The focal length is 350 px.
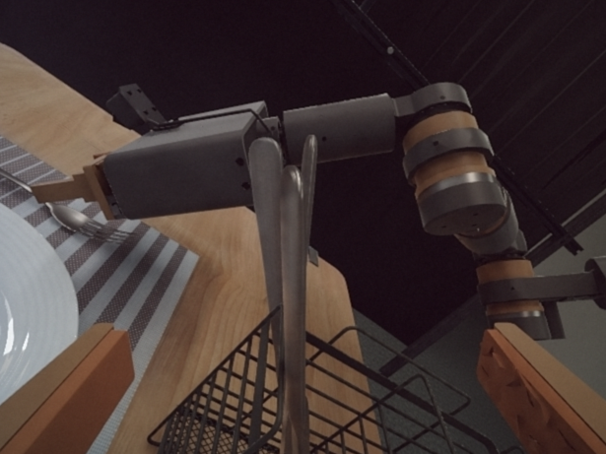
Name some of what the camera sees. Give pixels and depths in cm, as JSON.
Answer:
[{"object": "silver fork", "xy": [67, 220], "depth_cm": 29.9}, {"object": "silver knife", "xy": [294, 338], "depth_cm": 11.9}, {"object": "black wire cutlery basket", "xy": [260, 442], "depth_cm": 11.7}]

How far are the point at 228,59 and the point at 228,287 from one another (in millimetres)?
1235

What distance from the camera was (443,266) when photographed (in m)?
1.909

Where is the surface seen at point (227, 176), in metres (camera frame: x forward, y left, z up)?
(0.208, 0.045, 0.030)

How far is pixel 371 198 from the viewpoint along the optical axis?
1.740 m

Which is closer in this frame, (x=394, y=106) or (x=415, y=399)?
(x=415, y=399)

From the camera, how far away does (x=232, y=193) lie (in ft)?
0.699

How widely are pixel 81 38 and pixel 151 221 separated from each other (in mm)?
1309

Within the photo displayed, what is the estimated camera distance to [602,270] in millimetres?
410

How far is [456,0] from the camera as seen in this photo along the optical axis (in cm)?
134.4

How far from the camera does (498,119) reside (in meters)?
1.581

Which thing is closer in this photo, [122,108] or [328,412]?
[122,108]

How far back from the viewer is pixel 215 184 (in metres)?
0.211

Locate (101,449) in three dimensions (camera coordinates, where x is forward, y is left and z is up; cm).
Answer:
(20.2, 11.6, -12.9)

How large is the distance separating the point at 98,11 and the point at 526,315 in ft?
5.177

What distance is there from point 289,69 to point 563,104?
4.077 feet

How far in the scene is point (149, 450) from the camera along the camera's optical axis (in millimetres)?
220

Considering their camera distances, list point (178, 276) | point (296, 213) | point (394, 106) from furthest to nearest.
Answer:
point (178, 276) > point (394, 106) > point (296, 213)
